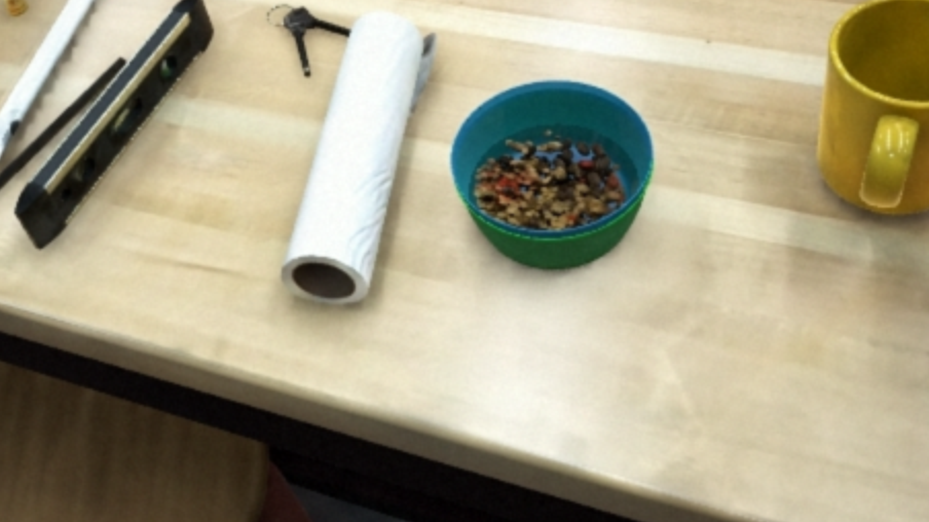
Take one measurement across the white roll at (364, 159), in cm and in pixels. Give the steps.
Real size ~ 5.3 cm
Edges: (316, 146), (396, 169)
Size in pixels = sqrt((396 - 316)**2 + (169 - 146)**2) = 83 px
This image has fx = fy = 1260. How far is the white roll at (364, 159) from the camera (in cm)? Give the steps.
Depth = focal length * real size / size in pixels = 1260 * 5.3 / 83 = 80.5 cm
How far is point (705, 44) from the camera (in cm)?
85.5
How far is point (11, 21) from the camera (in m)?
1.025
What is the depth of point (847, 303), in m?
0.709
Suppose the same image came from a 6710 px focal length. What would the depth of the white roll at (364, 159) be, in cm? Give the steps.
Depth = focal length * real size / size in pixels = 6710 * 5.3 / 83 = 428.5 cm
